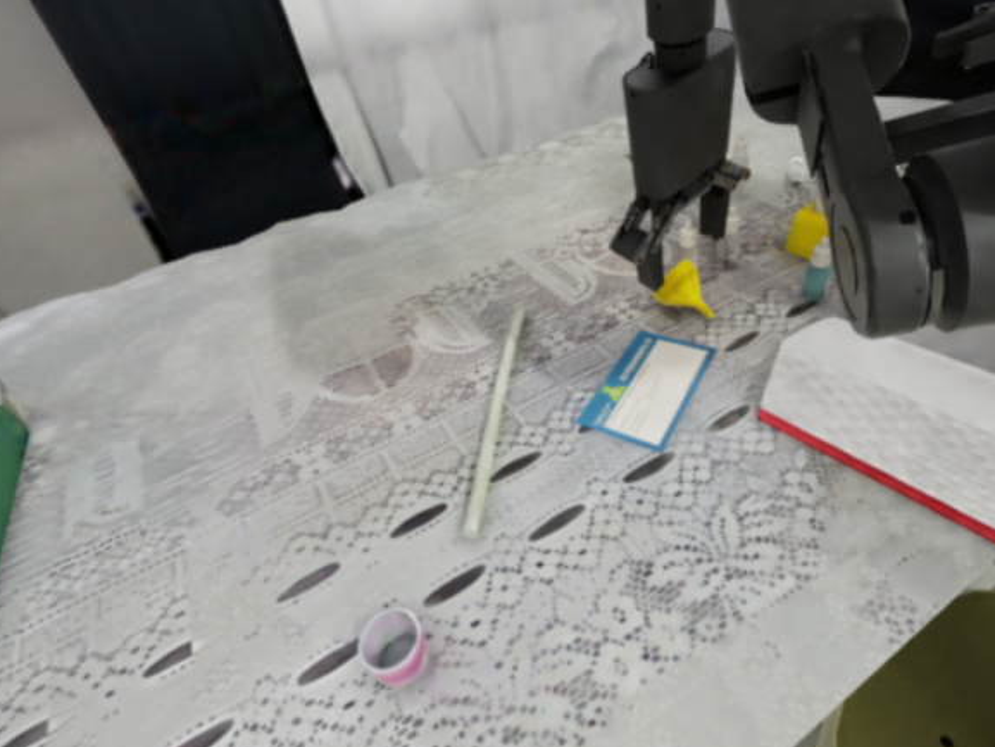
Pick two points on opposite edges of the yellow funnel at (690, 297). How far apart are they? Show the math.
Real span: about 6.3 cm
Edge pixels: (667, 274), (710, 317)
Span in pixels = sqrt((710 - 667)^2 + (317 - 274)^2) = 61 px
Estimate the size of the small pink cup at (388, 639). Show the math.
Real span: about 4.4 cm
Edge pixels: (370, 621), (421, 672)
Span in pixels = sqrt((421 - 370)^2 + (672 - 621)^2) = 72 px
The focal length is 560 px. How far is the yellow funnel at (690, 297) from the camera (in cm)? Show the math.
Distance = focal length * real span / span in pixels = 560 * 6.3 / 61 = 57.8 cm
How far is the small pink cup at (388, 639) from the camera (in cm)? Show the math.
Distance = focal length * real span / span in pixels = 560 * 4.4 / 72 = 34.2 cm
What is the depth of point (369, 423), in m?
0.522
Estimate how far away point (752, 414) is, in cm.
47.1
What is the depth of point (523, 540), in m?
0.405
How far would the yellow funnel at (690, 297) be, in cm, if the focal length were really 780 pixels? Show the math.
Distance = focal length * real span / span in pixels = 780 * 6.3 / 61 = 80.6 cm
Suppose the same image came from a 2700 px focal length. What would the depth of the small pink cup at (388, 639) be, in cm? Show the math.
Distance = focal length * real span / span in pixels = 2700 * 4.4 / 72 = 165.0 cm
